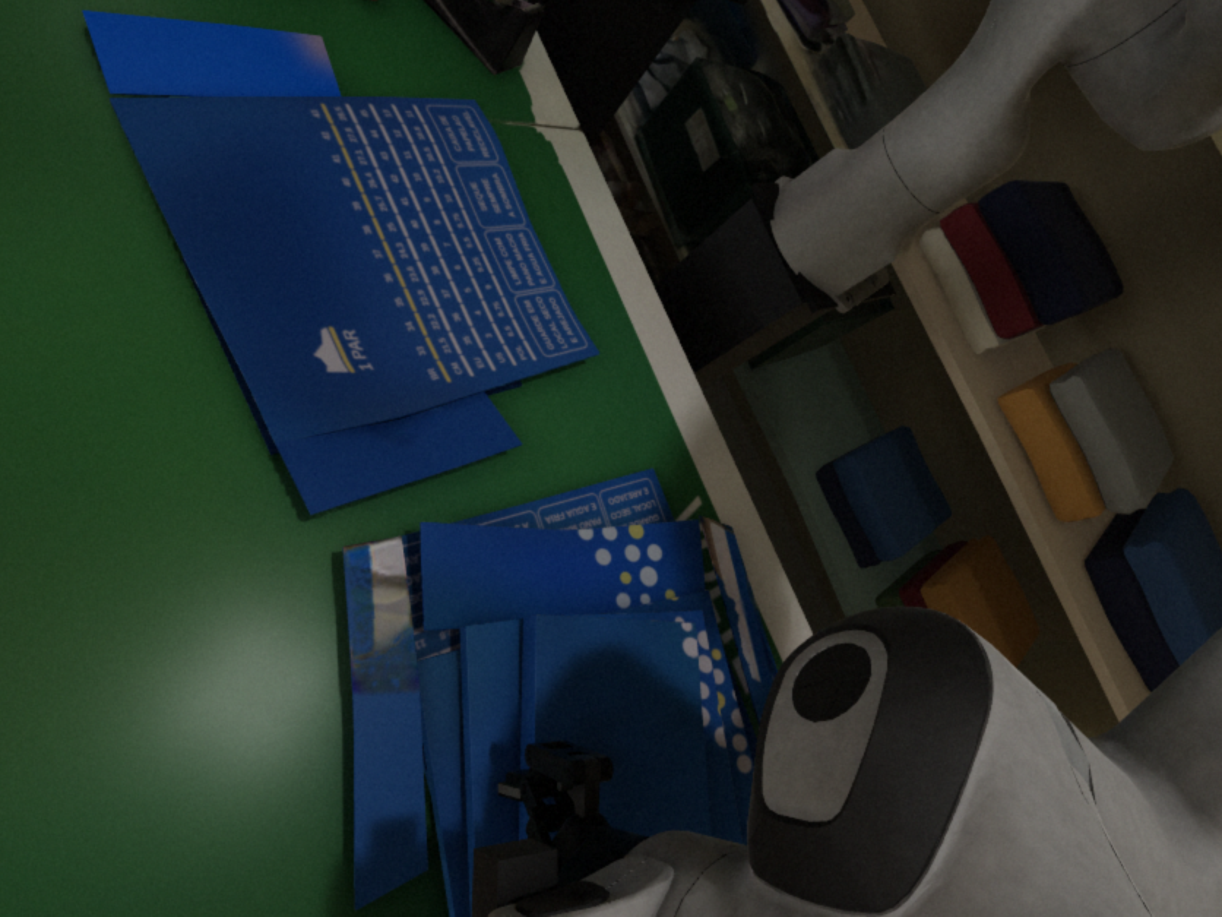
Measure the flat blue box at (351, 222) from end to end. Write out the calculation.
Physical span ≈ 40.7 cm
Edges: (264, 29), (462, 464)
Apparent span = √((462 − 264)² + (464 − 29)²) = 478 px
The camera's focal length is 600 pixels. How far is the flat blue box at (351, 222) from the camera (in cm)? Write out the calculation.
Distance = focal length × physical span / apparent span = 600 × 40.7 / 478 = 51.1 cm
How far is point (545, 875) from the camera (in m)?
0.23
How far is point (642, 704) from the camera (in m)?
0.45
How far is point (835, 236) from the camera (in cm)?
66.8
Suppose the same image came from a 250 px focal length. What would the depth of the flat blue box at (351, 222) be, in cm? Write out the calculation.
Distance = focal length × physical span / apparent span = 250 × 40.7 / 478 = 21.3 cm
